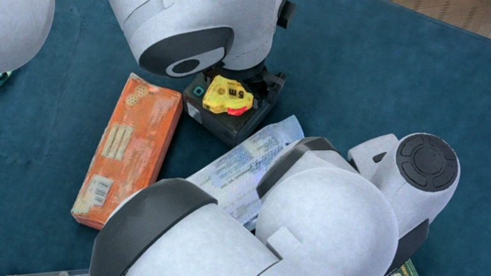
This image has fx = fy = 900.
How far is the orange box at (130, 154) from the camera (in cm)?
131.2
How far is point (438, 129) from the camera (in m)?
1.37
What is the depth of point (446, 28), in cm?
143.5
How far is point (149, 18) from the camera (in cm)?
97.6
